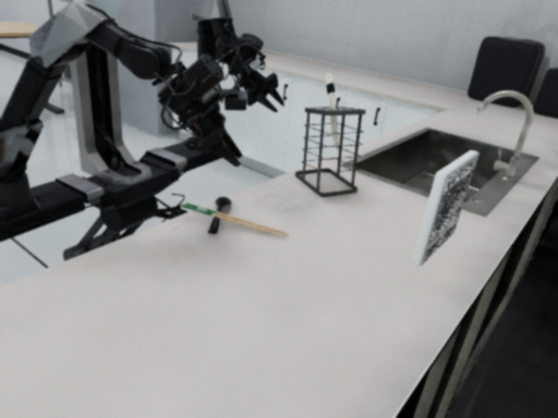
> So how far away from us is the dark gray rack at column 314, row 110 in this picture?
~1.10 metres
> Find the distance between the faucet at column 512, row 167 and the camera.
~1.36 metres
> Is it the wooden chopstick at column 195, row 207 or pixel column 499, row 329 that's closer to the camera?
the wooden chopstick at column 195, row 207
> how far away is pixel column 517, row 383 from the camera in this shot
~1.68 metres
